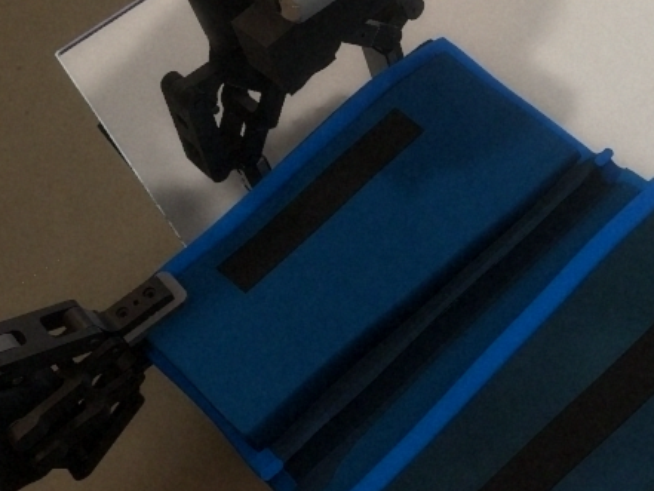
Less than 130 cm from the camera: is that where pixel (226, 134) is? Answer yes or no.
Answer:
yes
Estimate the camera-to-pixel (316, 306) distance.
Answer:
51.3 cm
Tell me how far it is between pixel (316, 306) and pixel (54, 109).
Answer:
130.1 cm
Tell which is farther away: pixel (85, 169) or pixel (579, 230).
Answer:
pixel (85, 169)
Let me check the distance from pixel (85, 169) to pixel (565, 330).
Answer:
124.6 cm
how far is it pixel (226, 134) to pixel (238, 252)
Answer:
6.8 cm
